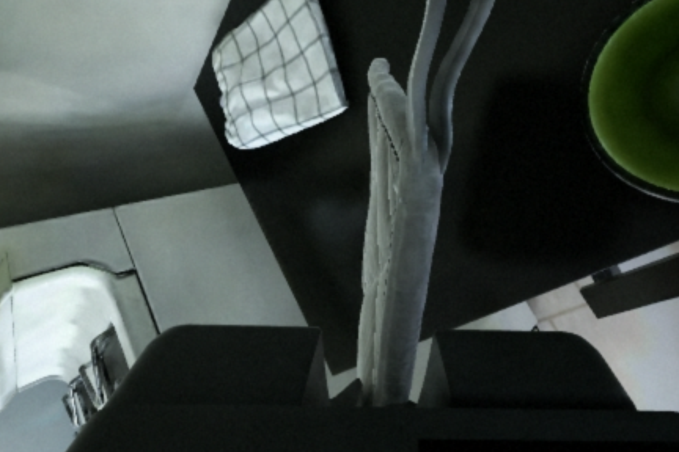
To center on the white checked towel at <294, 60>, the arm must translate left.
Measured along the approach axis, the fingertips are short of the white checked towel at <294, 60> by 36 centimeters.
